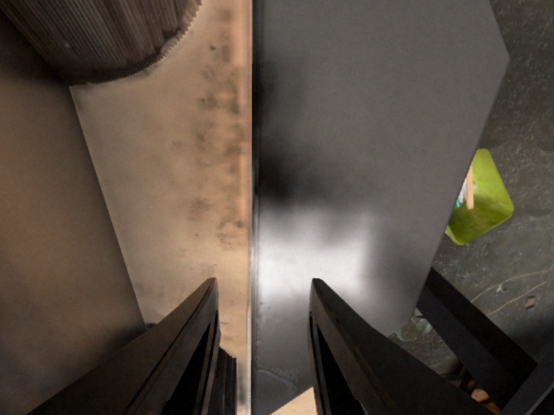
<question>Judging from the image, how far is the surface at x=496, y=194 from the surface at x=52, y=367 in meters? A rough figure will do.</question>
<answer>0.83 m or so.</answer>
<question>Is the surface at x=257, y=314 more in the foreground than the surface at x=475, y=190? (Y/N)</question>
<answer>Y</answer>
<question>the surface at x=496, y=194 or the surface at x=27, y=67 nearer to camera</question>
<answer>The surface at x=27, y=67 is in front.</answer>
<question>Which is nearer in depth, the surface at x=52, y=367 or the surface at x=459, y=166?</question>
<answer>The closer one is the surface at x=52, y=367.</answer>
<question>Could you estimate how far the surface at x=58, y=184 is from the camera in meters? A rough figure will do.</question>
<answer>Maybe 0.08 m.</answer>
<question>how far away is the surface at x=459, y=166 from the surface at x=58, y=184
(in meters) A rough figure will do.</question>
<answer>0.15 m</answer>
